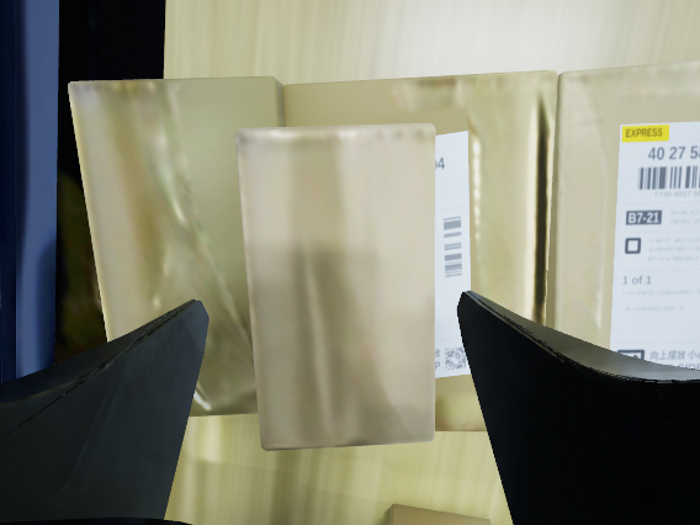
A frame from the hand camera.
Question: Identify the one closer to the camera: the small brown parcel at x=367, y=261 or the point at x=661, y=75.
A) the small brown parcel at x=367, y=261
B) the point at x=661, y=75
Answer: A

Question: Identify the one closer to the camera: the point at x=72, y=483 or the point at x=231, y=374.
A) the point at x=231, y=374
B) the point at x=72, y=483
Answer: B

Question: Identify the one closer to the camera: the point at x=533, y=428 or the point at x=604, y=120.
A) the point at x=533, y=428
B) the point at x=604, y=120
Answer: A

